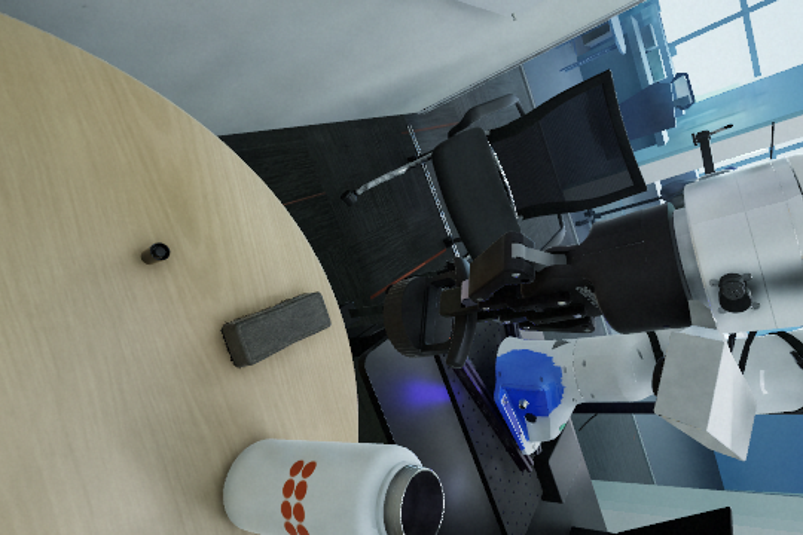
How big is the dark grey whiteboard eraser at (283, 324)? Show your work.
True size ≈ 12.7 cm
Opposite edges: (226, 349), (325, 307)
Size in pixels = sqrt((325 - 226)^2 + (349 - 307)^2) = 108 px
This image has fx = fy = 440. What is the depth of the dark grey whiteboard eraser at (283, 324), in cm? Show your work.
Depth = focal length * true size / size in pixels = 440 * 12.7 / 108 = 51.7 cm
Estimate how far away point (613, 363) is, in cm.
69.6
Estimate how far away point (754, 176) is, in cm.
21.7
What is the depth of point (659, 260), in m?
0.233
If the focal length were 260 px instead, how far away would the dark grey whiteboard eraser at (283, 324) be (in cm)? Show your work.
Depth = focal length * true size / size in pixels = 260 * 12.7 / 108 = 30.6 cm
